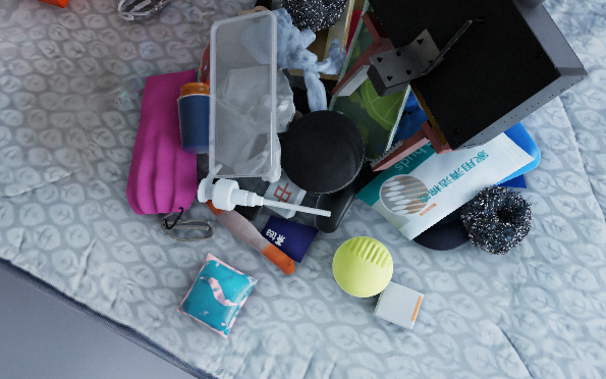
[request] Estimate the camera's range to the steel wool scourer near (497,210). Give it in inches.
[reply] 17.9 in
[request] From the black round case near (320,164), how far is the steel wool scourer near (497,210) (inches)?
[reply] 6.4 in
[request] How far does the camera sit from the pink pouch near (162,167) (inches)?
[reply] 19.8 in
